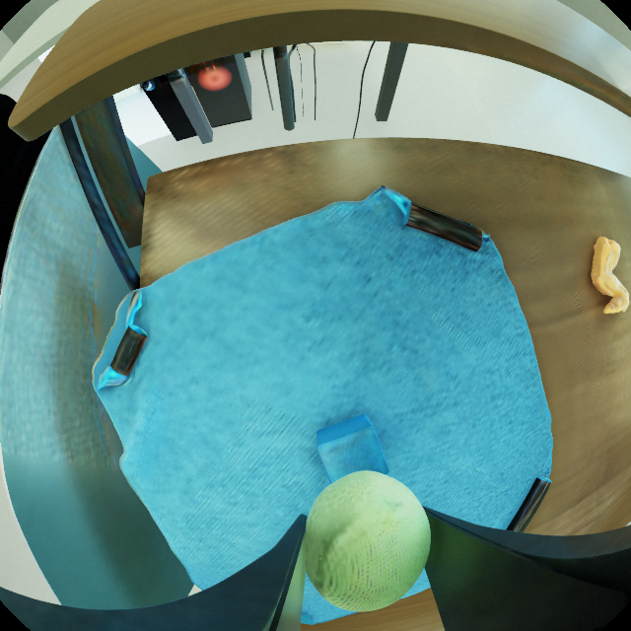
How far laterally do the gripper fingers have to travel to be aligned with the chicken wing at (605, 247)?
(a) 23.0 cm right
(b) 23.0 cm left
=> (a)
What is the depth gap between the gripper fingertips and the chicken wing at (605, 247), along the approach direction only?
(a) 25.6 cm
(b) 10.4 cm
(c) 40.1 cm
(d) 16.3 cm
=> (b)
In the wrist image, what vertical offset does the chicken wing at (605, 247) have from the end effector's pointing axis?
(a) 10.8 cm up
(b) 10.8 cm down
=> (a)
